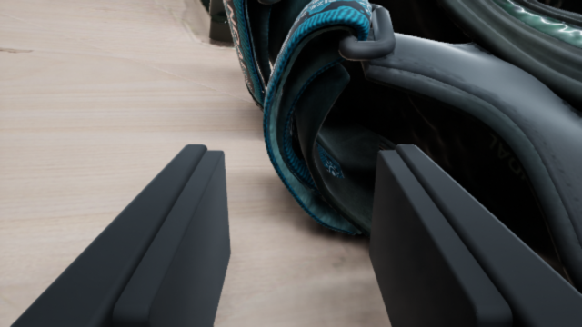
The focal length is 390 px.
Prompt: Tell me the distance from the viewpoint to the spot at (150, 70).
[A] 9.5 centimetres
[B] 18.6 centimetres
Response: [B] 18.6 centimetres

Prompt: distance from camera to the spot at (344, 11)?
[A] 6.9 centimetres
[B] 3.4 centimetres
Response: [A] 6.9 centimetres

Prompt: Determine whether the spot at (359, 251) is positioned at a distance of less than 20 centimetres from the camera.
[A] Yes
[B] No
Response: [A] Yes

